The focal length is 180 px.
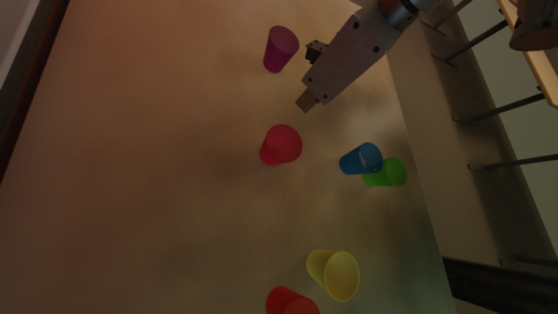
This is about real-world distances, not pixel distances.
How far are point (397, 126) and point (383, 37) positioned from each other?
21.83 inches

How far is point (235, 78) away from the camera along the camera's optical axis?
0.423 m

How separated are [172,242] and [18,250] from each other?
0.574 feet

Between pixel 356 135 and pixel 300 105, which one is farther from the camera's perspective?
pixel 356 135

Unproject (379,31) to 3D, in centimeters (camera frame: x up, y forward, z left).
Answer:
(11.3, 16.1, -9.1)

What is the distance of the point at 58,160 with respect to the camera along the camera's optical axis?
26.8cm

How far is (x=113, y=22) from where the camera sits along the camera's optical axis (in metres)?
0.351

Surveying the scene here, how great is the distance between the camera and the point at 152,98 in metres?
0.342

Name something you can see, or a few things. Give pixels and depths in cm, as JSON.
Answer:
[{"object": "blue plastic cup", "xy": [368, 153], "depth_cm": 45.2}, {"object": "yellow plastic cup", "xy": [340, 286], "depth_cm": 33.2}, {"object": "green plastic cup", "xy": [390, 172], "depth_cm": 48.0}, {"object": "purple plastic cup", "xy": [281, 46], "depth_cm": 45.6}, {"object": "red plastic cup", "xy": [284, 140], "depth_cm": 38.7}]

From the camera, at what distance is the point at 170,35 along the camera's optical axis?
0.388 metres

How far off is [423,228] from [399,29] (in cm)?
58.0

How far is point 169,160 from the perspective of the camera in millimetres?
325

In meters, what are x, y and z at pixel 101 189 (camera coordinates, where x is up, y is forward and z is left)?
(-0.050, 0.278, 0.277)

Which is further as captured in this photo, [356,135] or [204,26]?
[356,135]

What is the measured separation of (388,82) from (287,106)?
46.7 cm

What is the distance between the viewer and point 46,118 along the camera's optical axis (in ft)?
0.904

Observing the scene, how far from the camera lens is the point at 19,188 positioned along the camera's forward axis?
0.246 m
